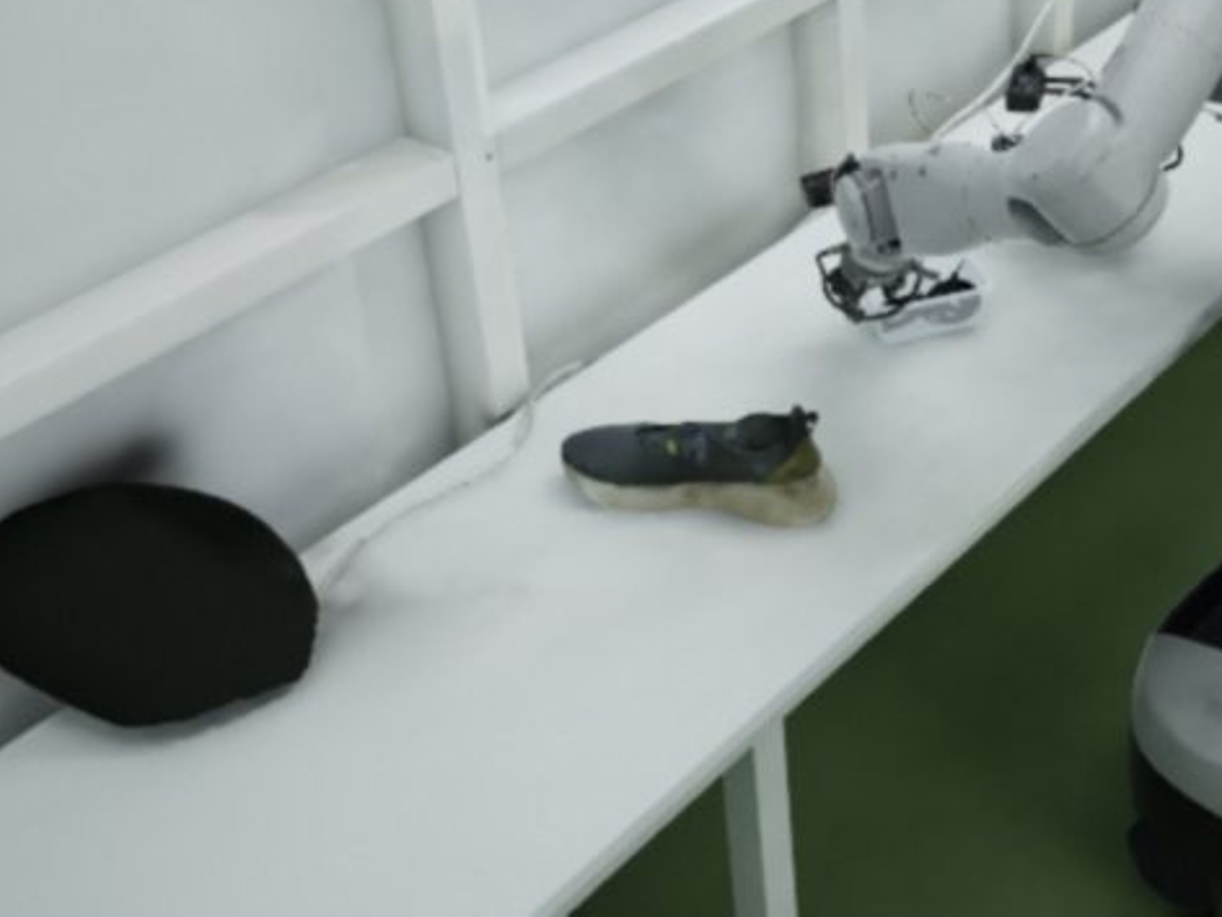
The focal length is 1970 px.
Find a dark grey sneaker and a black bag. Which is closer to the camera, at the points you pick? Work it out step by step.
Dark grey sneaker: pixel (777, 480), depth: about 188.7 cm
Black bag: pixel (135, 589), depth: about 170.6 cm
Compare the depths: 170.6 < 188.7
Answer: black bag
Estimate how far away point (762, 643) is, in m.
1.764
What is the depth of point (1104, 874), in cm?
248.2
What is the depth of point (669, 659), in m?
1.750
